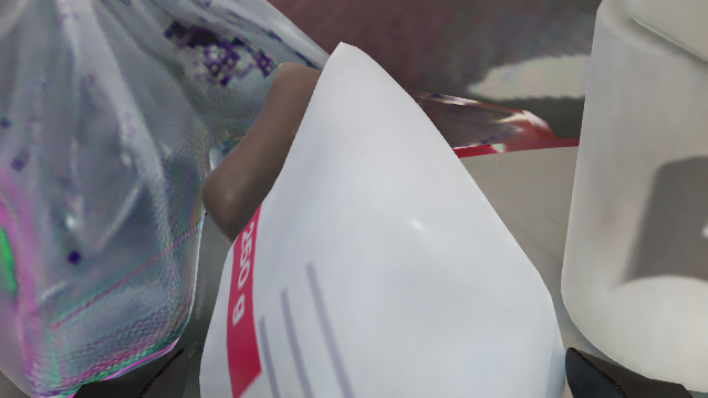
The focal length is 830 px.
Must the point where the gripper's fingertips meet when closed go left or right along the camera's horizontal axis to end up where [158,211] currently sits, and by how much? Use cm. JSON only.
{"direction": "left", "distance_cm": 6.1}

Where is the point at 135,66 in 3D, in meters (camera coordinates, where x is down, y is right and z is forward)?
(-0.039, -0.064, 0.243)

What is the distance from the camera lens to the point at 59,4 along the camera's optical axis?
0.776 ft

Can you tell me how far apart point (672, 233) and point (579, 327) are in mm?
60

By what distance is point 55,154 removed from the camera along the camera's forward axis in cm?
21.6

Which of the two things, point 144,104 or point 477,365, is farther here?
point 144,104

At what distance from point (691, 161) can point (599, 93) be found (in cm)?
3.8

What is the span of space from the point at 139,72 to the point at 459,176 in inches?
4.85

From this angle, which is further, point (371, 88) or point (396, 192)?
point (371, 88)

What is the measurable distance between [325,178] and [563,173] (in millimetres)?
268

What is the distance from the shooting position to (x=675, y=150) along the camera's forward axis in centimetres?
23.1

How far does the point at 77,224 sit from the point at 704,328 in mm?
184

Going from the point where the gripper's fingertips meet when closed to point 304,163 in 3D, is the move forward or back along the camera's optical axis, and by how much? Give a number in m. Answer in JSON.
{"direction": "back", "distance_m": 0.032}

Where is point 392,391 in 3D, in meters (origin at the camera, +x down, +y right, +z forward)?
(0.035, 0.007, 0.149)

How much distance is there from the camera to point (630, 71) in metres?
0.235

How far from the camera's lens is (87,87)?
0.750 ft

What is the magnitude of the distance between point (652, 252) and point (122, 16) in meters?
0.174

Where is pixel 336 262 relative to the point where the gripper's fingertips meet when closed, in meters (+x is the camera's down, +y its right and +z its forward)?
(-0.025, -0.008, -0.049)

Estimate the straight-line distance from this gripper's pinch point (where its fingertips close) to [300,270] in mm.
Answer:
51

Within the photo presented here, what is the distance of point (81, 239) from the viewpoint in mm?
214

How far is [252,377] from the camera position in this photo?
0.564ft

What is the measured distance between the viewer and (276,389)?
0.163 metres

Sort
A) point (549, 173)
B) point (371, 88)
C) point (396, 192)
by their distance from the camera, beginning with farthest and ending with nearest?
1. point (549, 173)
2. point (371, 88)
3. point (396, 192)

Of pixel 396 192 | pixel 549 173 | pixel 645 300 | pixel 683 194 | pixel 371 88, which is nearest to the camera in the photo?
pixel 396 192

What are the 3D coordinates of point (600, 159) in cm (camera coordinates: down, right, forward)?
(-1.2, 7.6, 25.8)

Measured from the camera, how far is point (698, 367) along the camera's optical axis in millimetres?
259

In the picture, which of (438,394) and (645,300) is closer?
(438,394)
